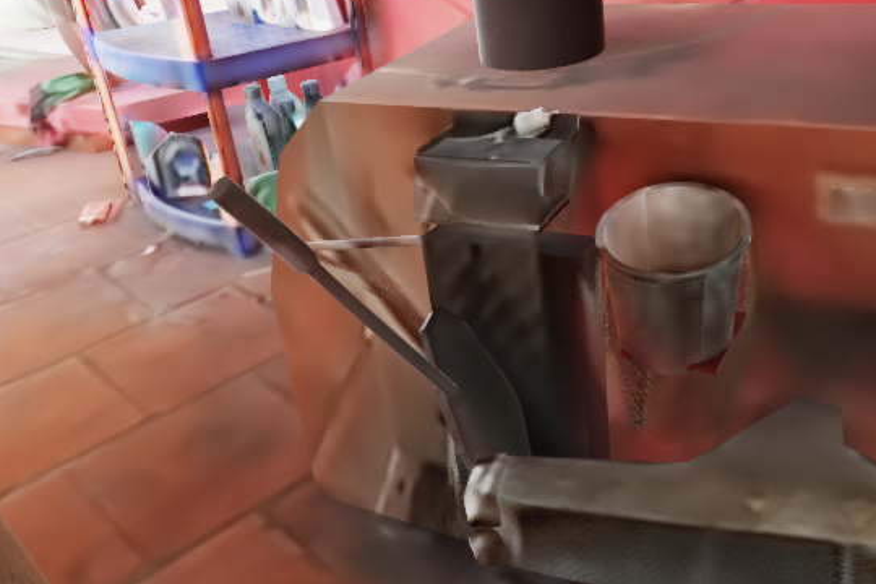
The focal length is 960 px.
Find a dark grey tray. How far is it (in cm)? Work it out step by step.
Position in the image: (539, 180)
Opposite edges: (413, 160), (572, 175)
Span in the image = √((572 − 413)² + (175 − 160)²) = 160 px
True span ≈ 14.5 cm
Distance = focal length × true span ÷ span in the image = 960 × 14.5 ÷ 160 = 87.0 cm
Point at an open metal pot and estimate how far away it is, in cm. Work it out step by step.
Position in the image: (652, 253)
Opposite edges: (674, 182), (674, 374)
Span in the image = 374 − 182 = 192 px
True span ≈ 16.5 cm
Distance = focal length × true span ÷ span in the image = 960 × 16.5 ÷ 192 = 82.5 cm
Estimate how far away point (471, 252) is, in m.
0.88
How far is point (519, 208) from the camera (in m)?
0.83
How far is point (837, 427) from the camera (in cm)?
77.0
